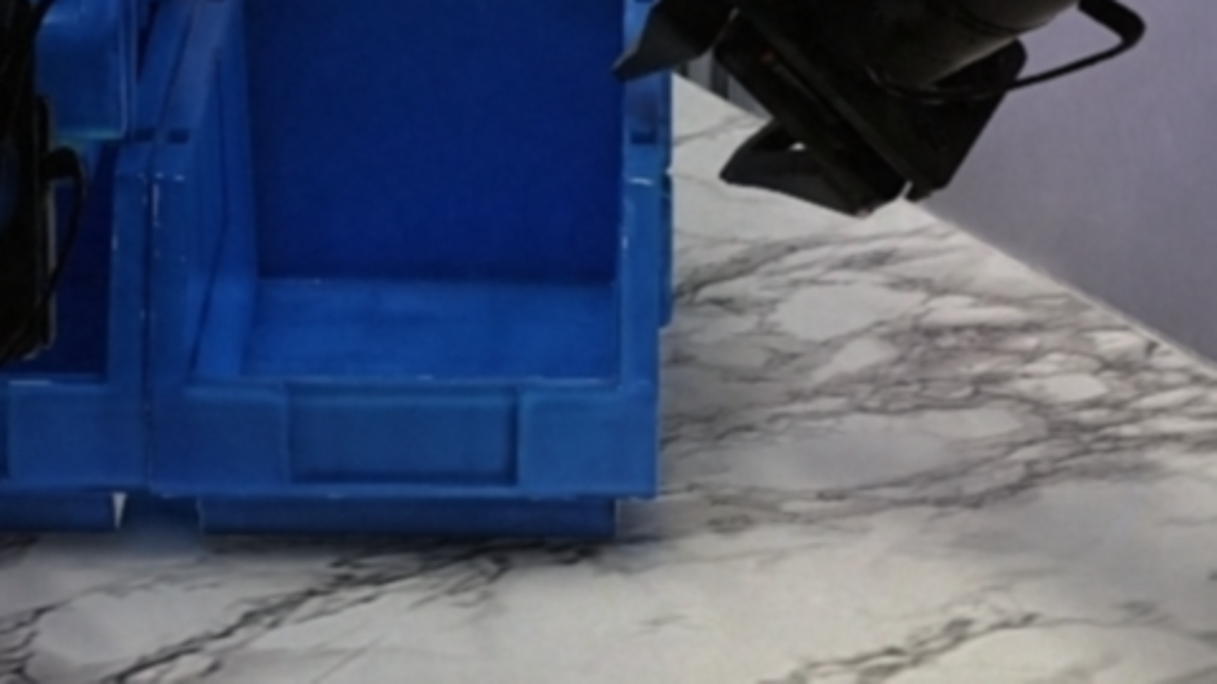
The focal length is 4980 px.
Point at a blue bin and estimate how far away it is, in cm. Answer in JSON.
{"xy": [385, 362], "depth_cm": 163.7}
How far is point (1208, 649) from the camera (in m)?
1.436
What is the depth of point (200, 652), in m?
1.443
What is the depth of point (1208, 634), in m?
1.445
